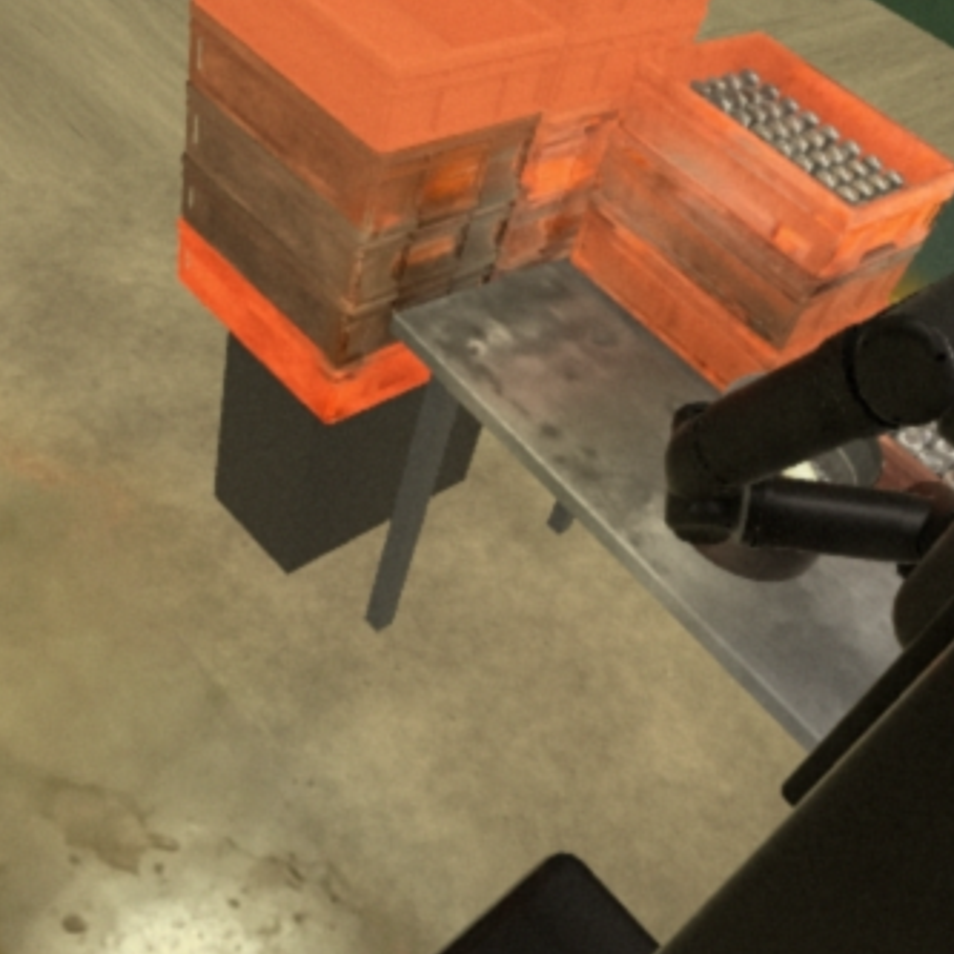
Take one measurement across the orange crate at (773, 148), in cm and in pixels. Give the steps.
Physical span: about 48.4 cm
Edges: (636, 56), (914, 243)
Apparent span = sqrt((914 - 636)^2 + (243 - 56)^2) = 335 px
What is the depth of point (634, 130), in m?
1.581
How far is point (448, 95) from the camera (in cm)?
135.8
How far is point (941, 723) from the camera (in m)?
0.559
